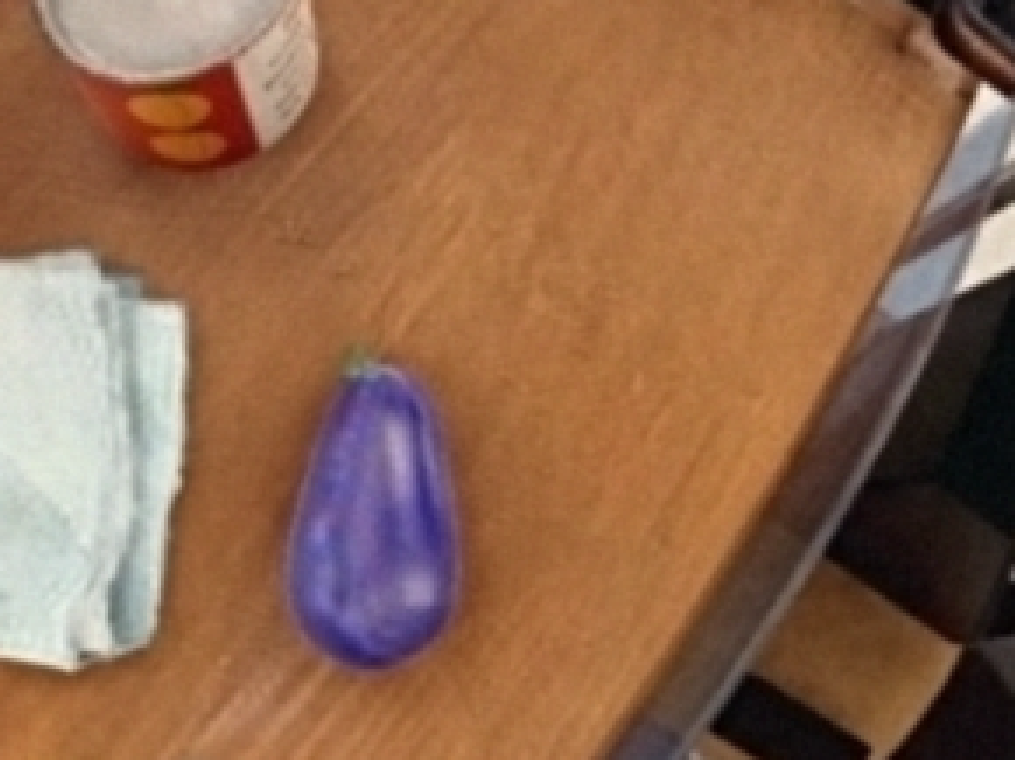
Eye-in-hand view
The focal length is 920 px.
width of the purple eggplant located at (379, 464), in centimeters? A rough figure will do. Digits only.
3

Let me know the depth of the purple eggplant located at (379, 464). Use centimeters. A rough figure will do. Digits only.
20

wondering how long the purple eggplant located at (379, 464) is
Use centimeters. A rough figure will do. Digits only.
7

